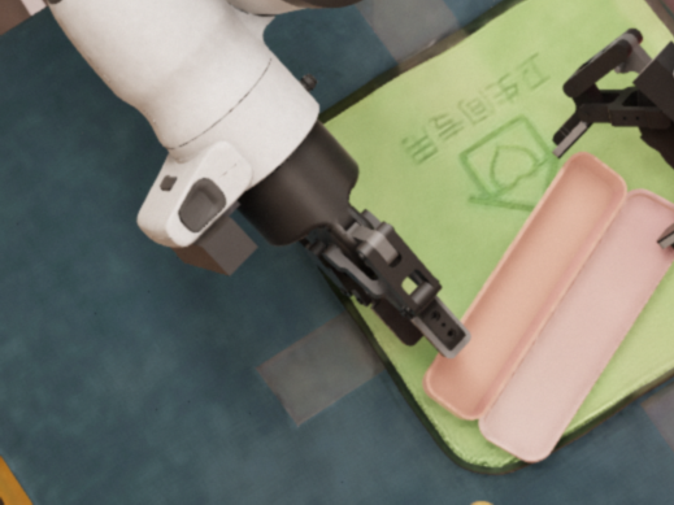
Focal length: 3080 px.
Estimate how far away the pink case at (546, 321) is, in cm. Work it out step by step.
Real size: about 19.2 cm
Edges: (479, 426), (631, 189)
Size in the image = sqrt((631 - 479)^2 + (426 - 189)^2) = 282 px
Distance from the camera = focal length * real size / size in the image = 3080 * 19.2 / 282 = 209.7 cm
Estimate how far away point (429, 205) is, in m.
2.063
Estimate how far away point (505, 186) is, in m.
2.061
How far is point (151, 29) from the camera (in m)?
1.825
